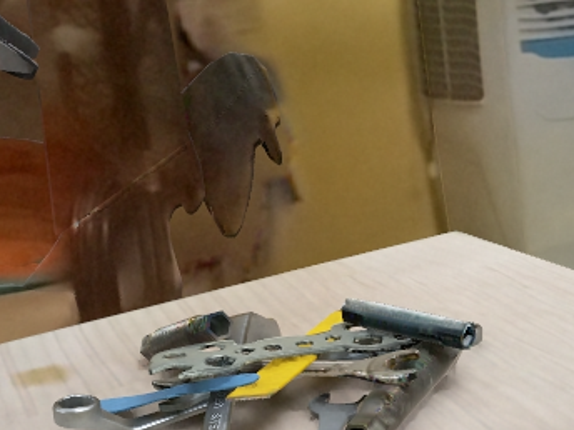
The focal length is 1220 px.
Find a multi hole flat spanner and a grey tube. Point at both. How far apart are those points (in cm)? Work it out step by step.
Multi hole flat spanner: pixel (259, 352), depth ≈ 62.2 cm
Grey tube: pixel (404, 320), depth ≈ 63.0 cm
Difference in the image plane ≈ 7.6 cm
Depth difference = 63.0 − 62.2 = 0.8 cm
Straight-line distance = √(difference in the image plane² + depth difference²) = √(7.6² + 0.8²) = 7.6 cm
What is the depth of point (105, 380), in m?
0.695
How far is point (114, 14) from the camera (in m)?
1.677
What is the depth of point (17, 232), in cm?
182.3
